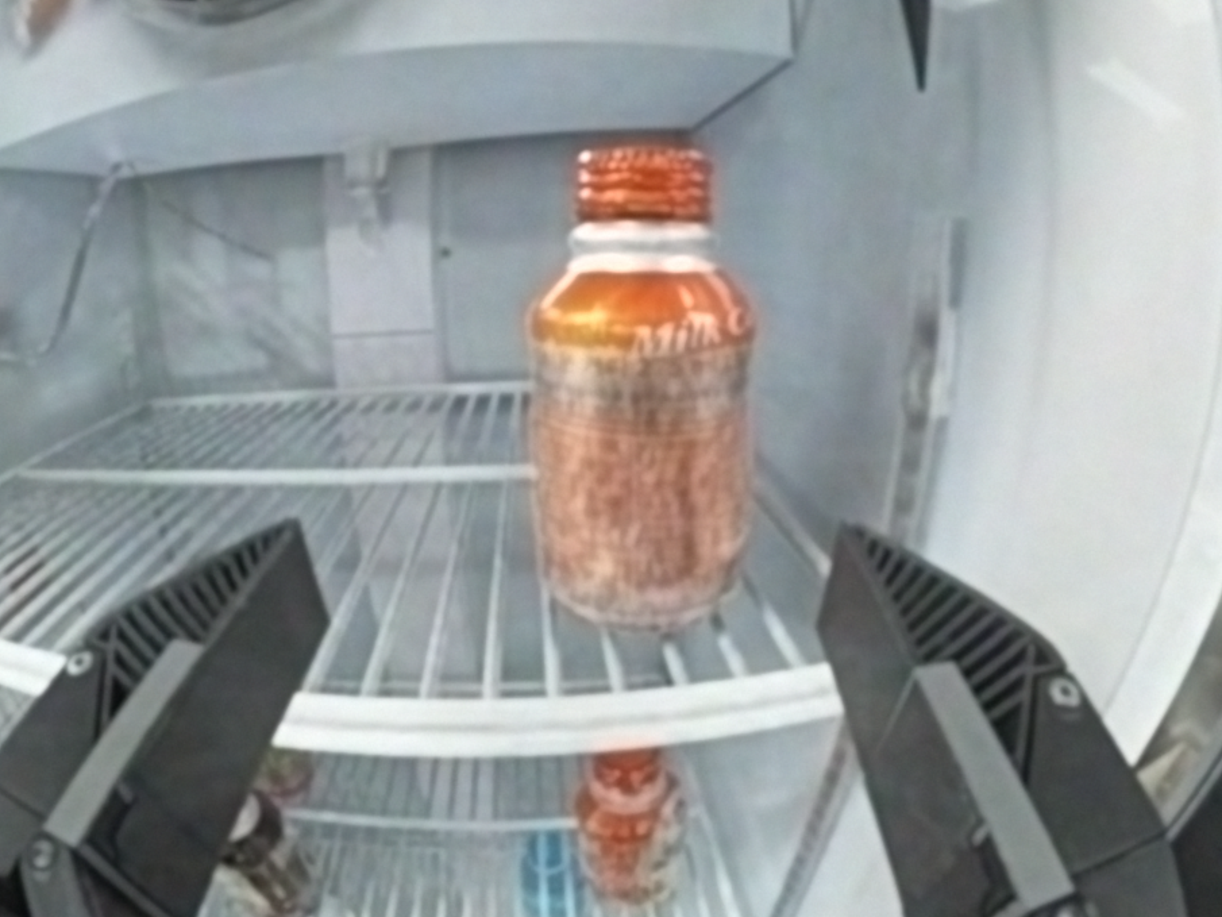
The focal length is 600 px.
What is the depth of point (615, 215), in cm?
14.1
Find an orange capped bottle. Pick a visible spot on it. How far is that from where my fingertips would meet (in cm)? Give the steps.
Where the fingertips would meet: pixel (569, 528), depth ≈ 12.1 cm
Orange capped bottle: pixel (663, 407), depth ≈ 13.8 cm
Ahead = object depth - fingertip depth = 13.8 - 12.1 = 1.7 cm
Right of the fingertips ≈ 2.1 cm
Down from the fingertips ≈ -2.5 cm
Straight-line distance = √(ahead² + right² + down²) = √(1.7² + 2.1² + (-2.5)²) = 3.7 cm
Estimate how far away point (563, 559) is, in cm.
15.9
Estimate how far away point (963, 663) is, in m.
0.065
